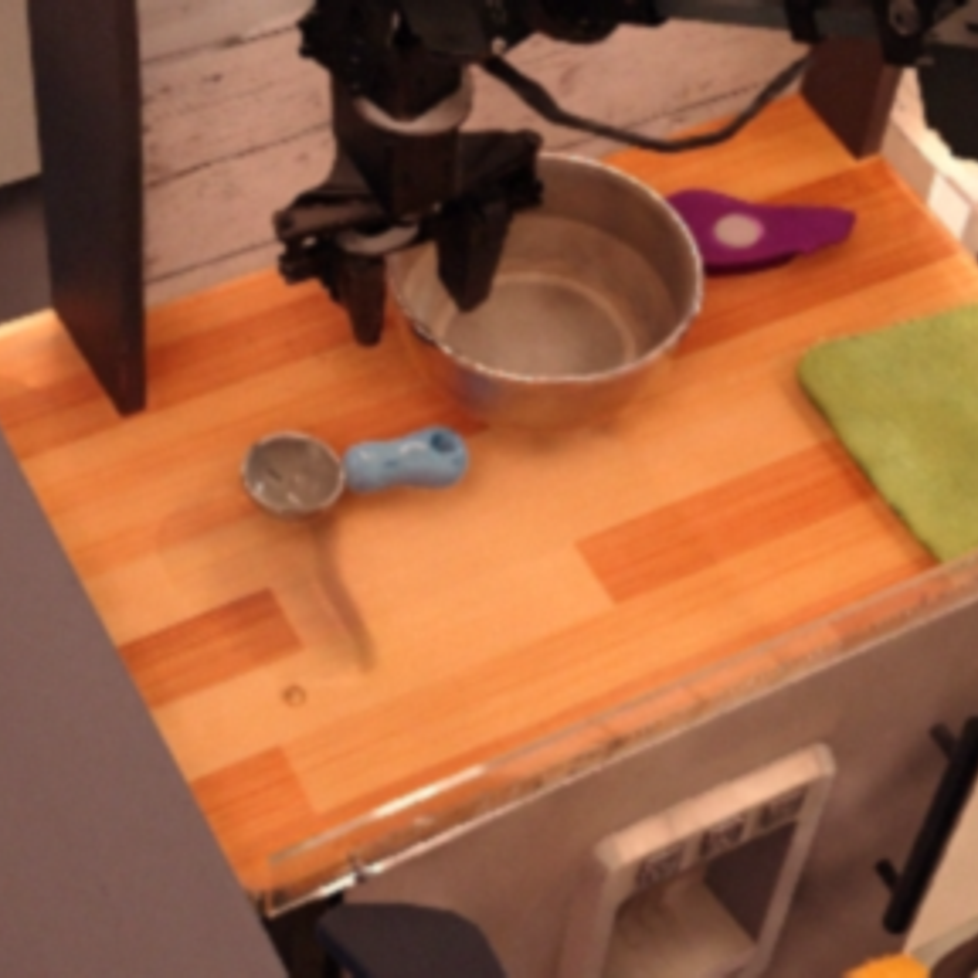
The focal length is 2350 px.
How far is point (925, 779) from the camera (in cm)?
104.9
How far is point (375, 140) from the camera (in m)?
0.78
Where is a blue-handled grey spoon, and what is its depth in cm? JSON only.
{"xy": [307, 483], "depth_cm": 85.4}
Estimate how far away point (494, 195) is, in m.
0.82
